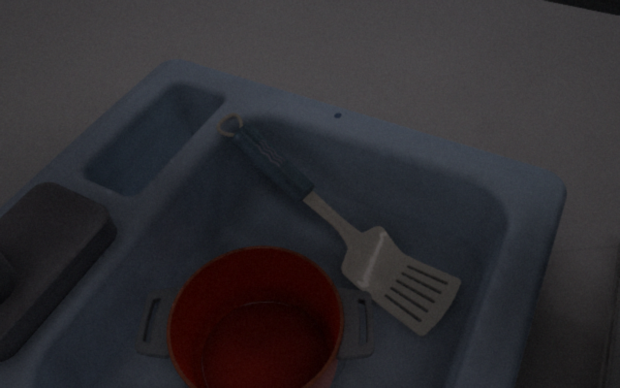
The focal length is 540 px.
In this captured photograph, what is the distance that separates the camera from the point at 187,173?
1.033ft

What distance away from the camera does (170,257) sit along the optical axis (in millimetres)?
321

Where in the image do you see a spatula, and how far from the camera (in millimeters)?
[370, 255], 333 millimeters

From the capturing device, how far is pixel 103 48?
22.72 inches

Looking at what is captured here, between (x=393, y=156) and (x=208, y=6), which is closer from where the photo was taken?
(x=393, y=156)

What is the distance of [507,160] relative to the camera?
31.2cm

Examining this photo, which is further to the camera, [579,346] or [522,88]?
[522,88]

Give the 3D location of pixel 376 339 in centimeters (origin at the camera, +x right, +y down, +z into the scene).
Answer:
(3.8, 8.3, 31.0)

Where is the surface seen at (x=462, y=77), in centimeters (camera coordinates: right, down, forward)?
(14.7, -11.2, 52.1)

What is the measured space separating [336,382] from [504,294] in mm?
103

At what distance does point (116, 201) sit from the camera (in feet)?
0.986

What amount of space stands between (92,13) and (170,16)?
0.094m

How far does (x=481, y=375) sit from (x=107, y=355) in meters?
0.192

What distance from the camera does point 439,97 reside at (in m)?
0.503

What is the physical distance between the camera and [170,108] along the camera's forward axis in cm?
37.5

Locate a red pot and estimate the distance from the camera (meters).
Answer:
(297, 309), 0.321 meters

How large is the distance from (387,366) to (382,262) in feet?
0.210

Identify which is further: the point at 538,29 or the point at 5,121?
the point at 538,29

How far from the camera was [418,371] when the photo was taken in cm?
29.6
